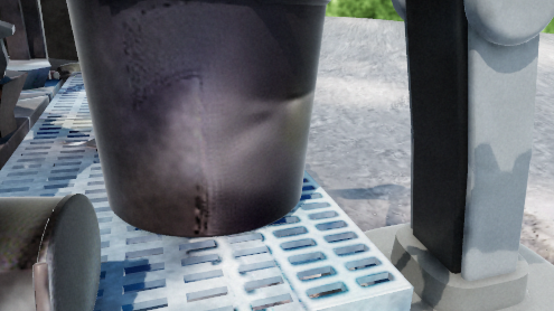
Query: Length of the straight line joining the spot at (198, 178) and the dark metal bucket located at (236, 69)?
Result: 8.2 cm.
Query: Length of the straight line joining the spot at (507, 29) and the spot at (72, 82)?
Result: 76.0 cm.
Query: Length of the straight line joining the spot at (155, 83) and the spot at (300, 273)?
Result: 15.8 cm.
